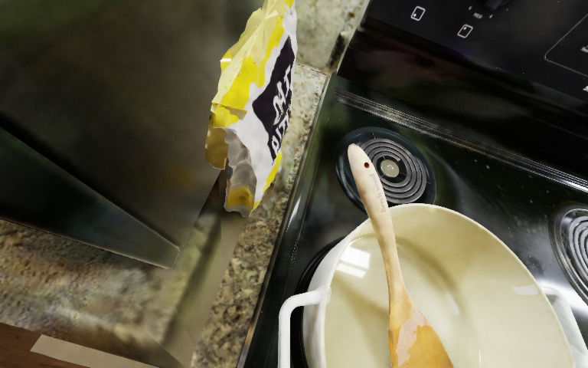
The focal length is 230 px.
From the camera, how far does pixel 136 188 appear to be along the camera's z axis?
175 millimetres

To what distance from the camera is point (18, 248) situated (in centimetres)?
30.1

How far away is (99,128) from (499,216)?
22.61 inches

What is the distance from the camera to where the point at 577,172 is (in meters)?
0.50

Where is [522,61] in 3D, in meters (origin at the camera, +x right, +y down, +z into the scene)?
(0.336, -0.180, 0.335)

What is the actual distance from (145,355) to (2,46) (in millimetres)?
341

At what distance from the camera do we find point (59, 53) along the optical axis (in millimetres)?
93

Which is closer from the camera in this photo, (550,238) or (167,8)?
(167,8)

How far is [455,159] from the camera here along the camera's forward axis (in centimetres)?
45.9

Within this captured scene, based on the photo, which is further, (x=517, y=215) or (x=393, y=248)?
(x=517, y=215)

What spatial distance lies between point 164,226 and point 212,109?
17.2cm

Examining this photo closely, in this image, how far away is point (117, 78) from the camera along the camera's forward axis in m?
0.12

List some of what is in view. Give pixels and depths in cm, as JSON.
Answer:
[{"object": "wooden utensil", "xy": [412, 326], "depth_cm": 26.0}]

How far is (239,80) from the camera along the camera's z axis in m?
0.15

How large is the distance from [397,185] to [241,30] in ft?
1.06

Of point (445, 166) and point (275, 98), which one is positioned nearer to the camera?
point (275, 98)

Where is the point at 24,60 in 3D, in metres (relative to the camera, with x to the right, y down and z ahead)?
(-0.098, -0.045, 0.083)

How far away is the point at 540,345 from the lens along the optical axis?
230 millimetres
